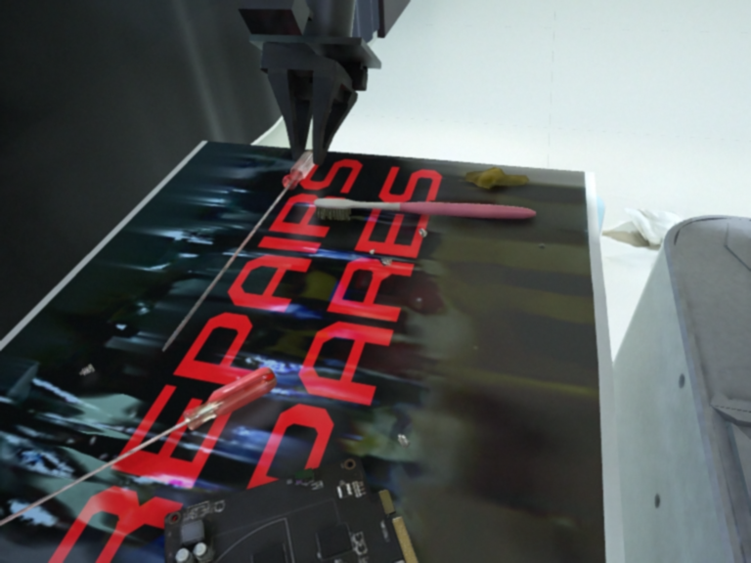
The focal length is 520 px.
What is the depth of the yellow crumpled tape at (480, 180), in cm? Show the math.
Physical span ≈ 5.6 cm
Edges: (465, 179), (525, 175)
Span in the image = √((525 - 465)² + (179 - 175)²) = 60 px
Depth = focal length · physical span / span in the image = 520 · 5.6 / 60 = 48.5 cm
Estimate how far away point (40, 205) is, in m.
0.471
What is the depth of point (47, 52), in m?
0.458
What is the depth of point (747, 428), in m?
0.276
